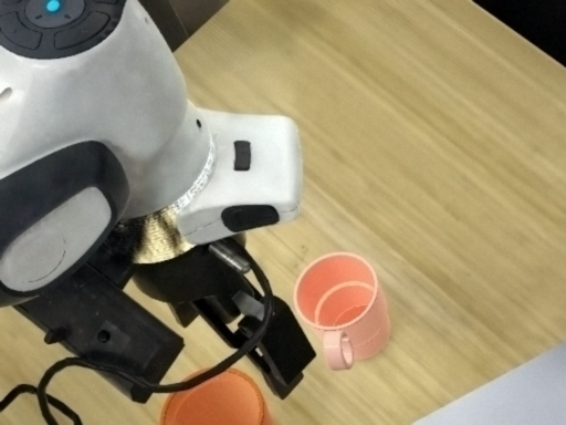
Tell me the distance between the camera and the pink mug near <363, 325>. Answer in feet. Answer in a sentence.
The depth is 4.6 feet.
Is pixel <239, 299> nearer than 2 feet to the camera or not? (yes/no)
No
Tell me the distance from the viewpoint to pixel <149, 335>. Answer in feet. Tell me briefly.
3.6 feet.
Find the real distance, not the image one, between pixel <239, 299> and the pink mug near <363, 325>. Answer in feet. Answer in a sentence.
My estimate is 0.7 feet.
